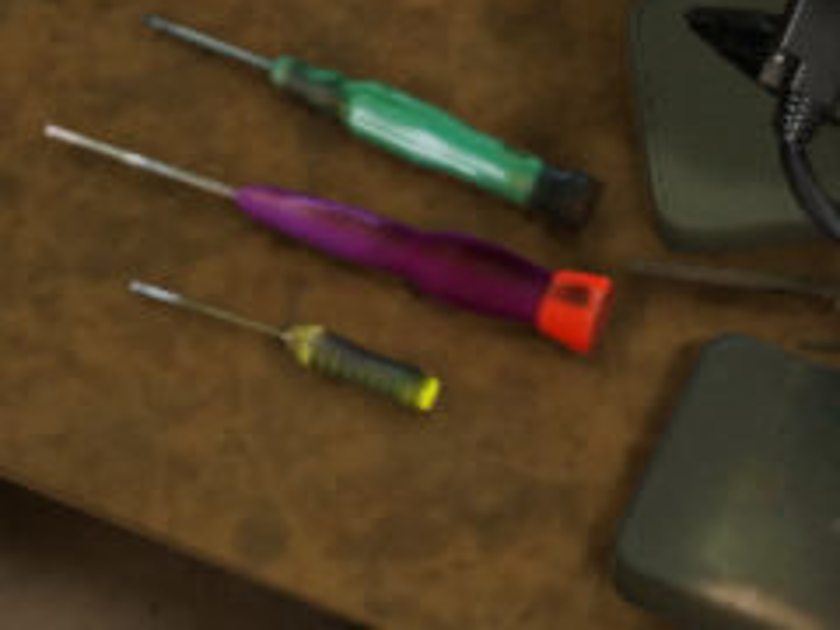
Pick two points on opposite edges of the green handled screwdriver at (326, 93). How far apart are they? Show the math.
Real span ≈ 14.1 cm
Edges: (143, 15), (595, 209)
Apparent span = √((595 - 143)² + (209 - 15)²) = 492 px
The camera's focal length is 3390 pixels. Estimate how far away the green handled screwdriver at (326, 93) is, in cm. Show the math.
Depth = focal length × real span / apparent span = 3390 × 14.1 / 492 = 97.2 cm
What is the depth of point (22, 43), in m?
0.934
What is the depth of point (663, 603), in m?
0.841
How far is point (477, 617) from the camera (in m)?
0.851
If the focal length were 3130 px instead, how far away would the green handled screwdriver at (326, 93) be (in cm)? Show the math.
Depth = focal length × real span / apparent span = 3130 × 14.1 / 492 = 89.7 cm
